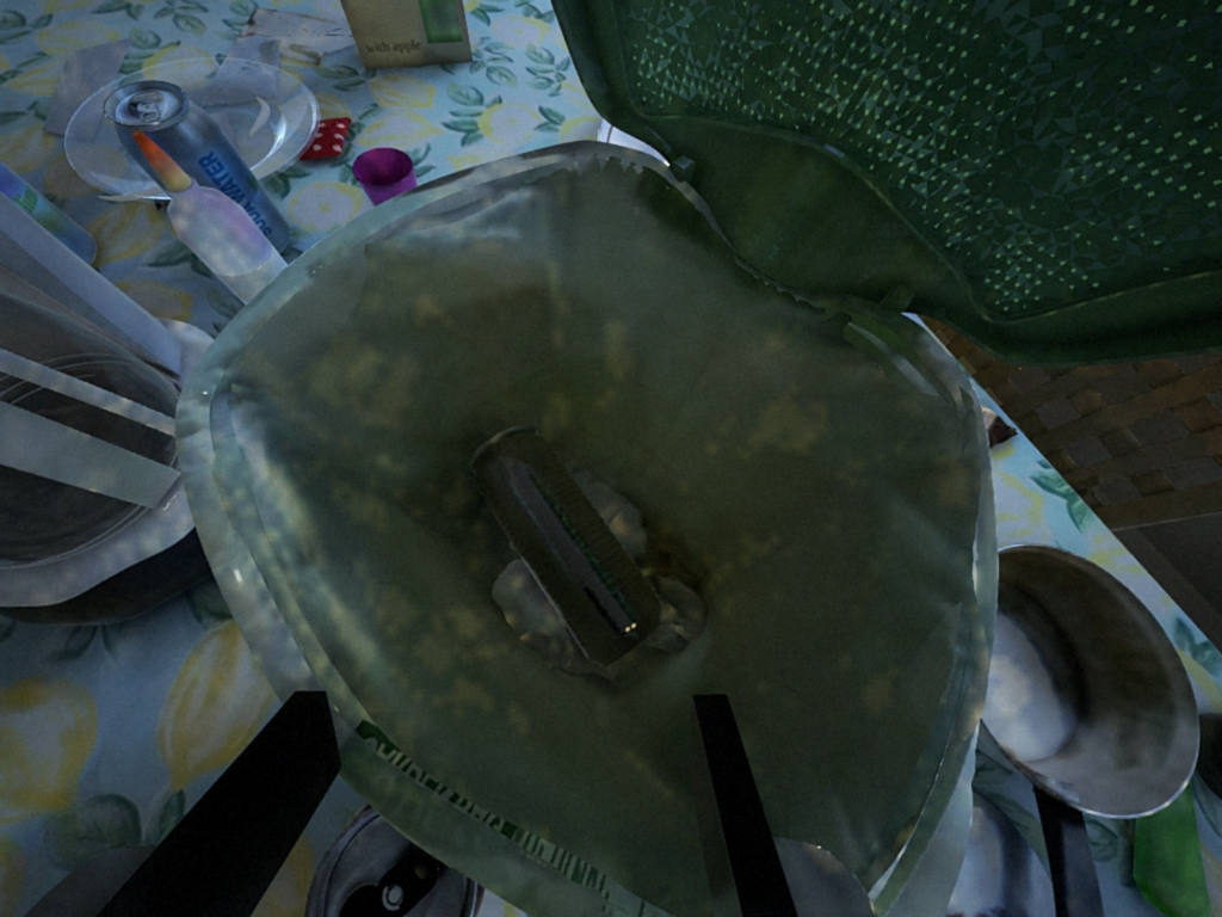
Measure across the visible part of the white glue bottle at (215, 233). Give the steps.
Actual span ~ 5.0 cm
Edges: (195, 254), (242, 207)
Apparent span = sqrt((242 - 195)**2 + (254 - 207)**2) = 66 px
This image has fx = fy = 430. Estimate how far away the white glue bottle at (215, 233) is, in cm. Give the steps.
Depth = focal length * actual span / apparent span = 430 * 5.0 / 66 = 32.6 cm
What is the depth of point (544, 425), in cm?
31.6
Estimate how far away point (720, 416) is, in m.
0.220
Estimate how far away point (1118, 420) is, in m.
0.507
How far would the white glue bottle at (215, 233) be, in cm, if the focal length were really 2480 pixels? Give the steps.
Depth = focal length * actual span / apparent span = 2480 * 5.0 / 66 = 187.9 cm
